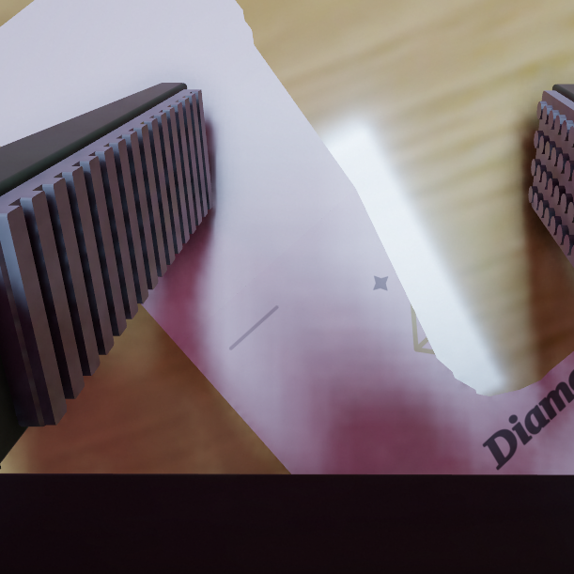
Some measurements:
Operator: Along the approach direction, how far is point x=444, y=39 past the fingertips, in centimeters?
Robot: approximately 1.5 cm
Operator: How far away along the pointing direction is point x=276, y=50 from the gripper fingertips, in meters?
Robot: approximately 0.014 m
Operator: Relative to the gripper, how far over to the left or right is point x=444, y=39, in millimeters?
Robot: right: 15 mm
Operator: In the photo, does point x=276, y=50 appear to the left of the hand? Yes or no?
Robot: yes
